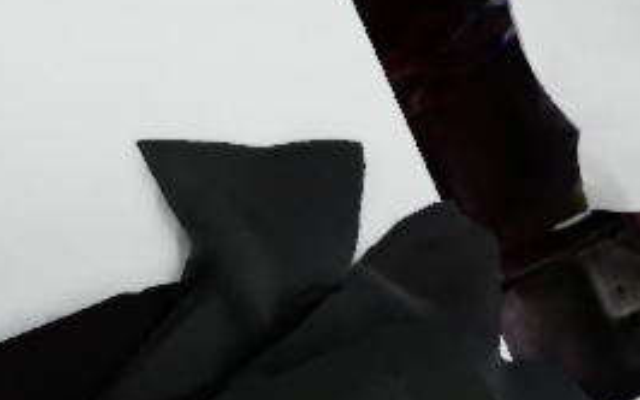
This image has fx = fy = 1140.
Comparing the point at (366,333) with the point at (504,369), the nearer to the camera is the point at (366,333).
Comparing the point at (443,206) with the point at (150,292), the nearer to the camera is the point at (150,292).
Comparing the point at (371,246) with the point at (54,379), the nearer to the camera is the point at (54,379).
